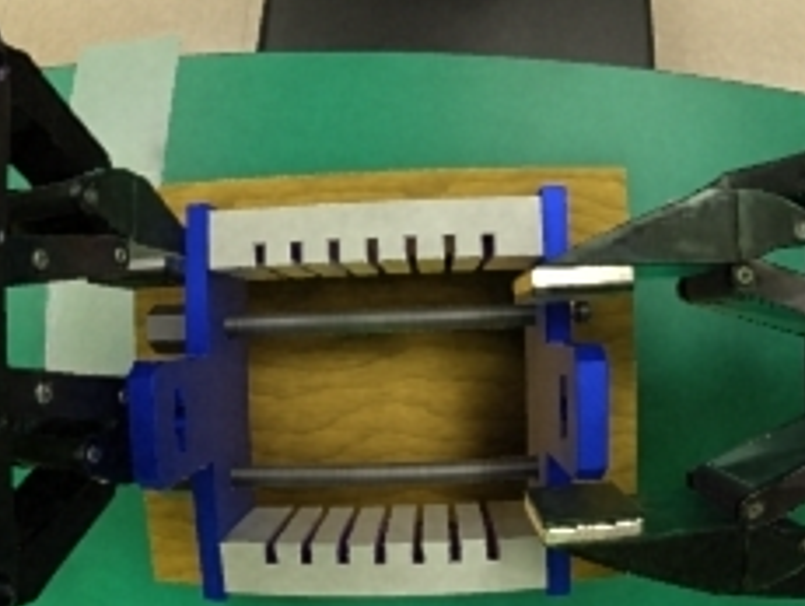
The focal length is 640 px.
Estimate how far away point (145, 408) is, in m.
0.114
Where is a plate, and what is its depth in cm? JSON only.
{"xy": [215, 432], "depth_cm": 14.8}
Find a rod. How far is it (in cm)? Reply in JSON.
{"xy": [460, 474], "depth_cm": 16.0}
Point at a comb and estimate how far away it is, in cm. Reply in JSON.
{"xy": [243, 232], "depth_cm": 14.8}
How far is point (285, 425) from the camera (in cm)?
17.9
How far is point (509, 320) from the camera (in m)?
0.163
